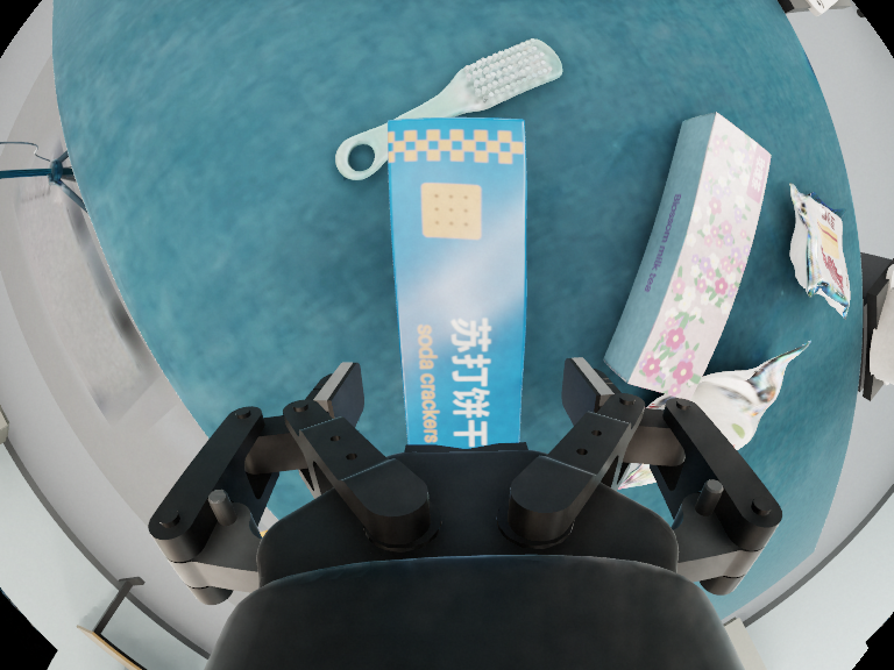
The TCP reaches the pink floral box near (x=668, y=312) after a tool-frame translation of one hundred twenty-eight millimetres to the right, eighteen millimetres up and fifty millimetres forward.
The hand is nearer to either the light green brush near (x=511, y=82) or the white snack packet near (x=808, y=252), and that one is the light green brush.
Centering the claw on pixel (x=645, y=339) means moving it one hundred fifteen millimetres to the right and zero millimetres up.
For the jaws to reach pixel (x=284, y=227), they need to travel one hundred twenty millimetres to the left, sixty-six millimetres up and ninety millimetres forward.
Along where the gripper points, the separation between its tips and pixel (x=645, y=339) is fifty-three millimetres.
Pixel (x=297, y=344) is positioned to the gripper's left.
